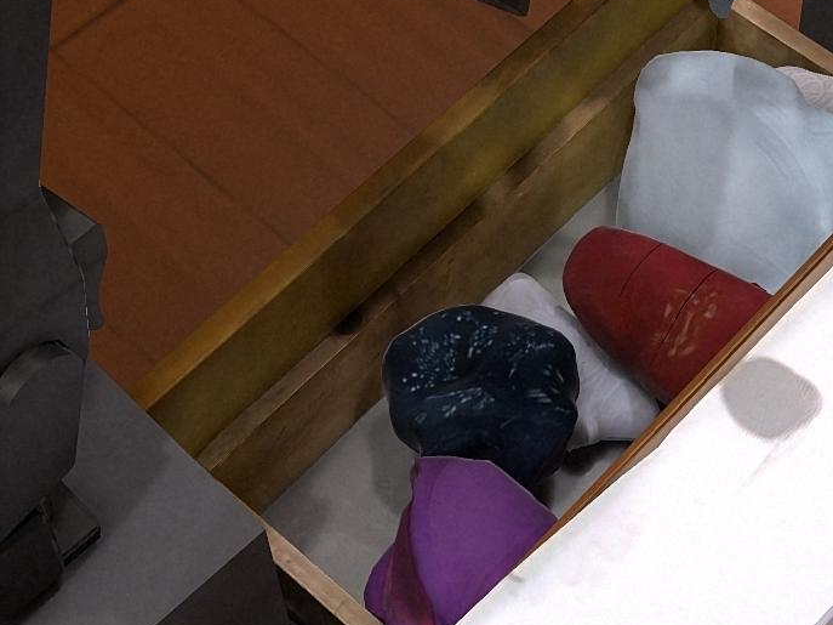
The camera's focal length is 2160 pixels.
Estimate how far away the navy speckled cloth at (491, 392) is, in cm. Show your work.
Actual size ~ 9.4 cm
Opposite edges: (383, 357), (576, 421)
Size in pixels = sqrt((576 - 383)**2 + (421 - 357)**2) = 203 px
Depth = focal length * actual size / size in pixels = 2160 * 9.4 / 203 = 100.0 cm
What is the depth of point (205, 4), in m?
1.51
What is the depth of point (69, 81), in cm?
146.4
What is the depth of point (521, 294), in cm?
101.2
